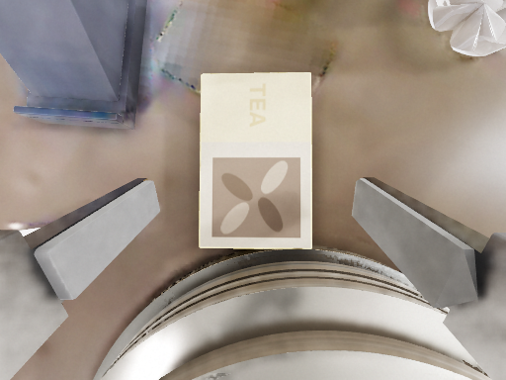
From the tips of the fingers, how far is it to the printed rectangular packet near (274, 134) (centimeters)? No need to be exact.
Approximately 4 centimeters.
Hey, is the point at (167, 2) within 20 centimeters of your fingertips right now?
Yes.
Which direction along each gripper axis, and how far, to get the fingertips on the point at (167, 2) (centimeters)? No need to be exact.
Left 6 centimeters, then up 10 centimeters, then forward 9 centimeters.
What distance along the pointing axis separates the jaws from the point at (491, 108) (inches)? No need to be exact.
Approximately 2 inches.
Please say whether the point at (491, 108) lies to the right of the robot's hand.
Yes.
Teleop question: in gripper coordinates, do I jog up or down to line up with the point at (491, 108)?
Up.
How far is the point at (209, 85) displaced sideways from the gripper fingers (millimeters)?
Left 24 millimeters.
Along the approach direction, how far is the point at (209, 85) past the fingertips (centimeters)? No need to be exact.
Approximately 4 centimeters.
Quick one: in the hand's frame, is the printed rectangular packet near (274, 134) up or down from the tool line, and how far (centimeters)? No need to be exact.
Up 2 centimeters.
